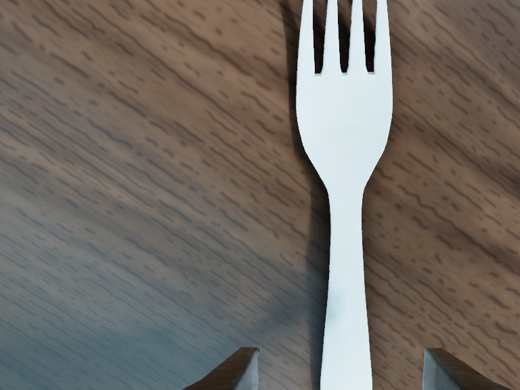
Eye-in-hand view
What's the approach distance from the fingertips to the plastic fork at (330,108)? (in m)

0.036 m.

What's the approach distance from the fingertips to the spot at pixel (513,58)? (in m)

0.037 m.

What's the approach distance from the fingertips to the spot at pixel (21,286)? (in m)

0.049 m.

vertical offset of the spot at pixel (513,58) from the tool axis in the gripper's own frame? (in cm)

In the gripper frame, the vertical correction needed to align with the spot at pixel (513,58) is 7.7 cm up.

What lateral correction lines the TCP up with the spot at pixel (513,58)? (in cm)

For the spot at pixel (513,58): 4.8 cm to the right.

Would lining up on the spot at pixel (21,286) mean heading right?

Nope.

